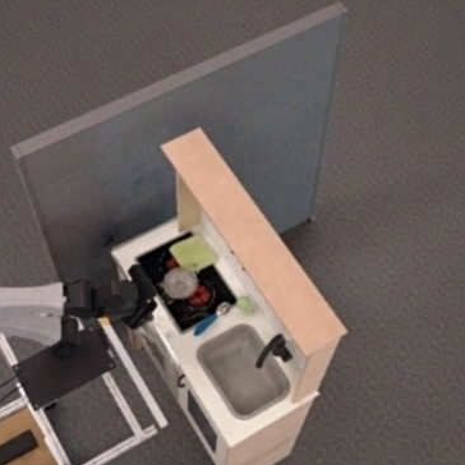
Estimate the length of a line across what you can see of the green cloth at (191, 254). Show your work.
True span ≈ 9.2 cm
Endpoints: (178, 263), (205, 246)
Span in pixels = √((205 - 178)² + (263 - 246)²) = 32 px
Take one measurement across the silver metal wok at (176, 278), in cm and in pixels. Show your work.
True span ≈ 8.6 cm
Endpoints: (173, 268), (184, 297)
Span in pixels = √((184 - 173)² + (297 - 268)²) = 31 px
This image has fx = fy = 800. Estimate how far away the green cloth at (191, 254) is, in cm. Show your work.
Distance from the camera = focal length × true span / span in pixels = 800 × 9.2 / 32 = 230.0 cm
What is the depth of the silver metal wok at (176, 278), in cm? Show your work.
Distance from the camera = focal length × true span / span in pixels = 800 × 8.6 / 31 = 221.9 cm
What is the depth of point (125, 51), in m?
3.51
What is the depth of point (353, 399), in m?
2.81
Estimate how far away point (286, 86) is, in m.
2.38
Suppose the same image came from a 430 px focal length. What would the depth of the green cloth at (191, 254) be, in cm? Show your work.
Distance from the camera = focal length × true span / span in pixels = 430 × 9.2 / 32 = 123.6 cm
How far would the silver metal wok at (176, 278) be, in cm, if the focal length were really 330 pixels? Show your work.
Distance from the camera = focal length × true span / span in pixels = 330 × 8.6 / 31 = 91.5 cm
